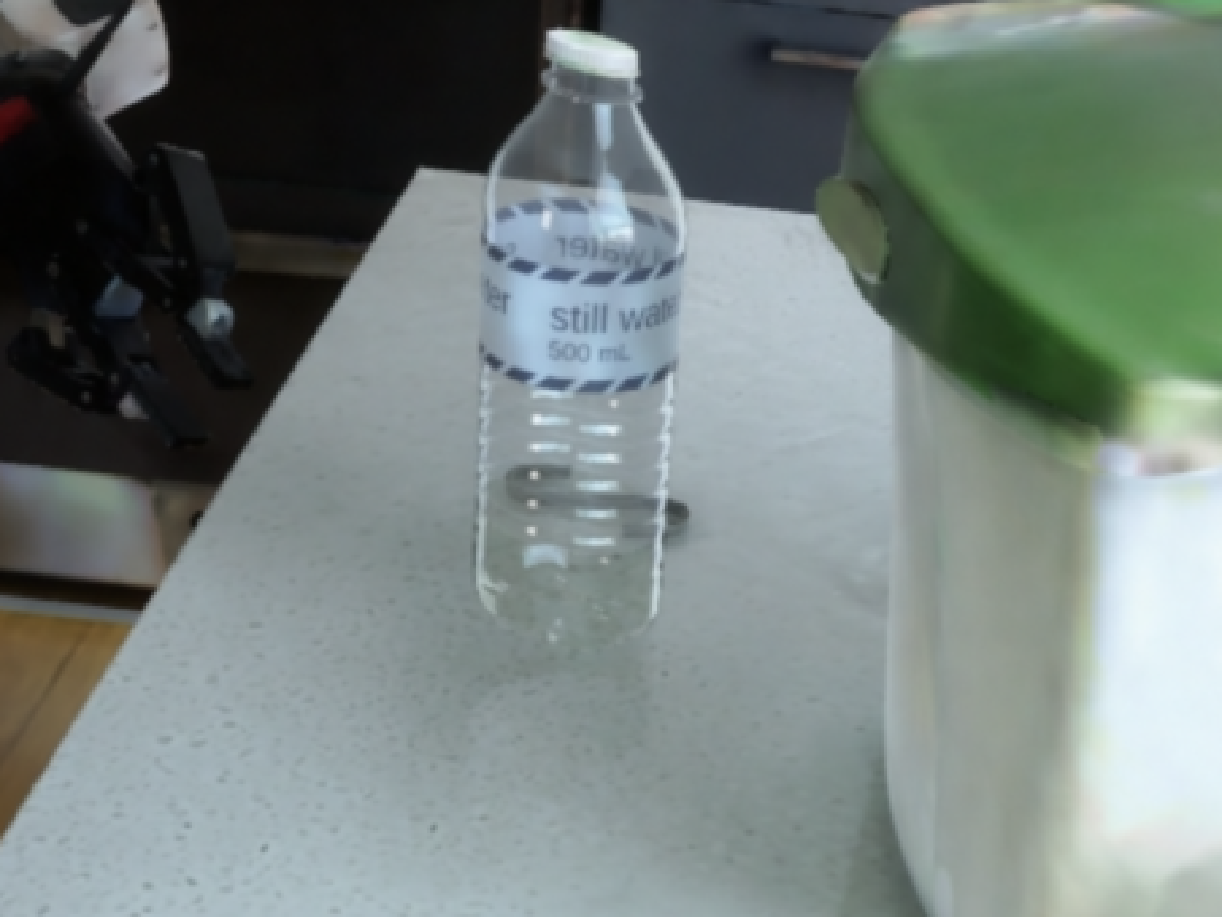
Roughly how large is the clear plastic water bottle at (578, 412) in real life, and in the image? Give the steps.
True size ≈ 18.6 cm
Opposite edges: (573, 651), (587, 73)
Size in pixels = √((587 − 573)² + (651 − 73)²) = 578 px
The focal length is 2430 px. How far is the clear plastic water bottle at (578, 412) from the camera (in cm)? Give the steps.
Distance from the camera = focal length × true size ÷ size in pixels = 2430 × 18.6 ÷ 578 = 78.2 cm
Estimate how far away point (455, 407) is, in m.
0.962
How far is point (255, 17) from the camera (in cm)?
219.5
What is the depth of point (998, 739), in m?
0.607
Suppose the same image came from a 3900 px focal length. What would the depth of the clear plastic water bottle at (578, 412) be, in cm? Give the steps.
Distance from the camera = focal length × true size ÷ size in pixels = 3900 × 18.6 ÷ 578 = 125.5 cm
